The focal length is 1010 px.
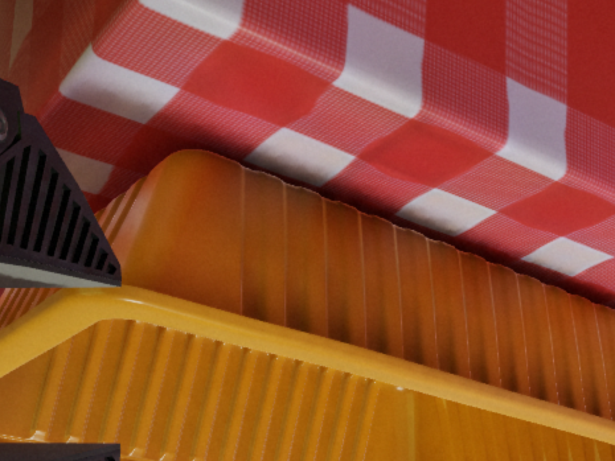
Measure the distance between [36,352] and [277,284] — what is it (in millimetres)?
67

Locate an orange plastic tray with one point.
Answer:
(455,362)

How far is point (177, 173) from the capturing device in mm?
286

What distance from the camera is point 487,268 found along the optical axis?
13.43 inches

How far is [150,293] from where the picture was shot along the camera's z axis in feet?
0.786

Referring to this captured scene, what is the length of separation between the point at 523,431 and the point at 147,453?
0.163m

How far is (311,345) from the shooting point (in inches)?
10.29

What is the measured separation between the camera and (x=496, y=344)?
1.065 ft

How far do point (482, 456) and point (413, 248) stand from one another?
172mm

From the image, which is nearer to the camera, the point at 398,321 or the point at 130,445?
the point at 398,321

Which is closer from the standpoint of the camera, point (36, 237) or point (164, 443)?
point (36, 237)

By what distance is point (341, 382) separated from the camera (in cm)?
48.5

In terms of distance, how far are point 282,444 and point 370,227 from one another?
17.9 centimetres

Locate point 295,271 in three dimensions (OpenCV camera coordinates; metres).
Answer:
(-0.003, 0.012, 0.290)

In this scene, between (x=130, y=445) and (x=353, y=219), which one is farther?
(x=130, y=445)

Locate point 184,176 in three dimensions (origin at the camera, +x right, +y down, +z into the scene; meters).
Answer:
(-0.033, -0.014, 0.286)

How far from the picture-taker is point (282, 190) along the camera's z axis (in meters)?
0.302

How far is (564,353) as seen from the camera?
345 mm
